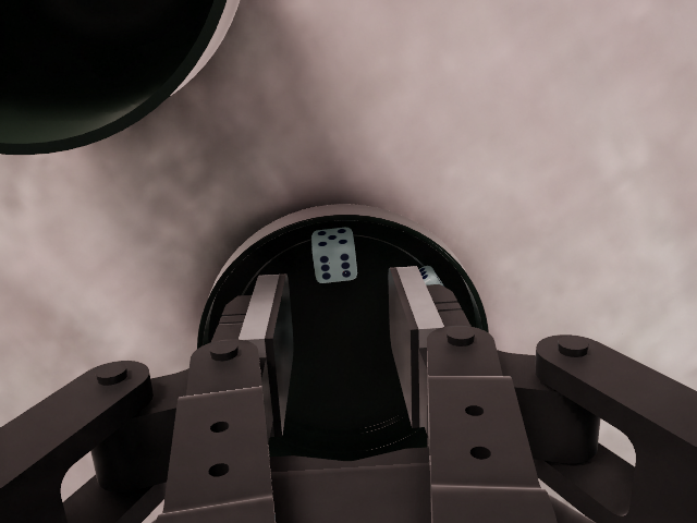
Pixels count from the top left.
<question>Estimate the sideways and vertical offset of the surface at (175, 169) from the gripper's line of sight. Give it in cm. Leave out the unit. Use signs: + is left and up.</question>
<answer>(4.4, 2.9)</answer>
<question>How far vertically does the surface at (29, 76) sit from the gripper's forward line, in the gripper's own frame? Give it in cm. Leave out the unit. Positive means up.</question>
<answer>5.5</answer>
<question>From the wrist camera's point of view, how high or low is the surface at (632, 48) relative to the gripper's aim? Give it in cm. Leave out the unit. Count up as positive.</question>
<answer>6.0</answer>
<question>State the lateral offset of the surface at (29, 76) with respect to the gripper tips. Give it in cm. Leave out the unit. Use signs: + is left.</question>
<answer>7.0</answer>
